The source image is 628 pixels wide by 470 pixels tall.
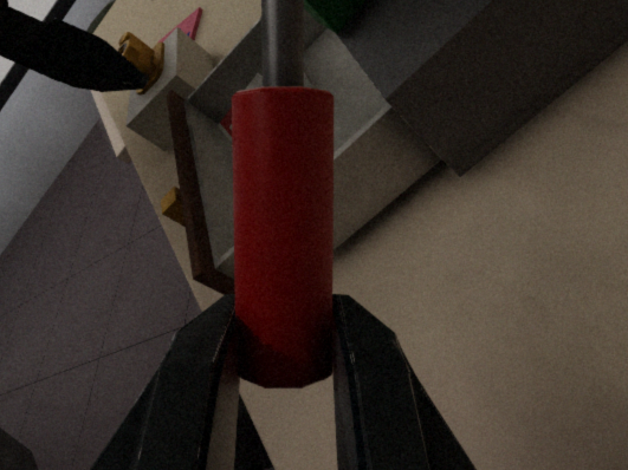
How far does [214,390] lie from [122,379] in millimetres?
1850

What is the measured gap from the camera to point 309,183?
0.089m

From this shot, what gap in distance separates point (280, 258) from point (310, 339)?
15 millimetres

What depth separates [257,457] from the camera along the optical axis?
1.462 ft

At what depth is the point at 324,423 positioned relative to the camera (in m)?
0.199

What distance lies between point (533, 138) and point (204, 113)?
0.194 metres

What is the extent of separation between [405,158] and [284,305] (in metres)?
0.128

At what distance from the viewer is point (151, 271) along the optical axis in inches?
77.07

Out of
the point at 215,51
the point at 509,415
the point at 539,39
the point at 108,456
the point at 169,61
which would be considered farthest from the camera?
the point at 215,51

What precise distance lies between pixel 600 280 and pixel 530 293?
0.020m

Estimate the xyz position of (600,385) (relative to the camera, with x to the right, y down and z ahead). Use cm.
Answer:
(7.5, 4.0, 14.6)

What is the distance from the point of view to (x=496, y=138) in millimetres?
201

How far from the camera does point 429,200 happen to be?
8.45 inches

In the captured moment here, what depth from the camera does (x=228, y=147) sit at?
1.043ft

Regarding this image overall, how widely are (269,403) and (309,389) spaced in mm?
22

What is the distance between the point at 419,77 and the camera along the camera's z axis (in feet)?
0.577

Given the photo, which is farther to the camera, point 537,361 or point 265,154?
point 537,361

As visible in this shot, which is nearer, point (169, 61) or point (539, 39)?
point (539, 39)

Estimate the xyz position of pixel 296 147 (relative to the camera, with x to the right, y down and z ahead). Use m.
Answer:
(-0.003, -0.014, 0.088)

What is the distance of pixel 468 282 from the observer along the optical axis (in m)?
0.187

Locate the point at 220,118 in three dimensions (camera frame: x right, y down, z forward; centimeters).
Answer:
(-5.6, -6.9, 32.8)

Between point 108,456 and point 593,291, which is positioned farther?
point 593,291

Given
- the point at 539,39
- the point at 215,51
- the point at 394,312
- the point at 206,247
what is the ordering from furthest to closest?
the point at 215,51
the point at 206,247
the point at 394,312
the point at 539,39
